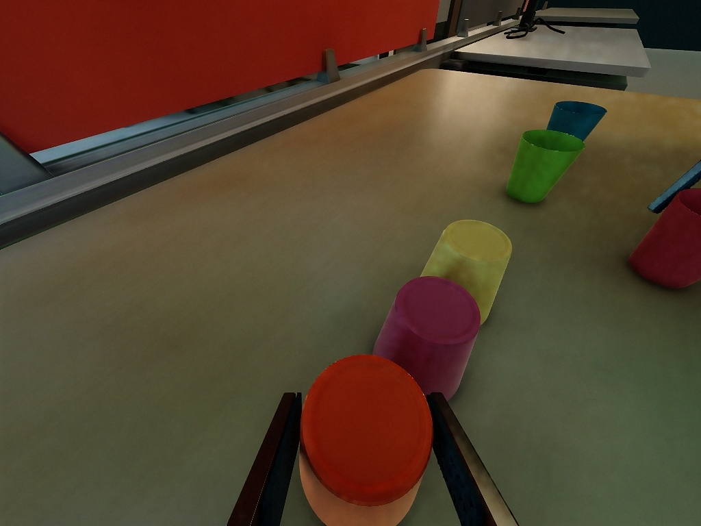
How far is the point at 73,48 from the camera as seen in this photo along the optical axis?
0.347 meters

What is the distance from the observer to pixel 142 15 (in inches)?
15.23

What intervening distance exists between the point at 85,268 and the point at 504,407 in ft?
1.503

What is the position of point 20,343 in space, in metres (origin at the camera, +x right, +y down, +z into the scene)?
(-0.308, 0.075, 0.244)

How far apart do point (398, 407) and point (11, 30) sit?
1.859 ft

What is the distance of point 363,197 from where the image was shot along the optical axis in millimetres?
410

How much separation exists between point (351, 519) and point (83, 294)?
0.347 meters

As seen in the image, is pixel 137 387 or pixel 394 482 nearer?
pixel 394 482

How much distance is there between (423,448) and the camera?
3.89 inches

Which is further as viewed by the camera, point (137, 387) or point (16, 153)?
point (16, 153)

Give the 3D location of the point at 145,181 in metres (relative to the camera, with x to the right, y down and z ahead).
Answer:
(-0.351, -0.140, 0.448)

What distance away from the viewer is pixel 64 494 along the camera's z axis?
170 millimetres

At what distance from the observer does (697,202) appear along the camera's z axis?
0.272 m

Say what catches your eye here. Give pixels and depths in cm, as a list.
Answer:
- green plastic cup [534,173]: 36.0 cm
- orange-red plastic cup [351,460]: 9.7 cm

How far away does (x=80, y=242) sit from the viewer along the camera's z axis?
1.124 ft

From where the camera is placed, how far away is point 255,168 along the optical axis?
1.574ft

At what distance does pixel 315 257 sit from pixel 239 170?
0.274 meters
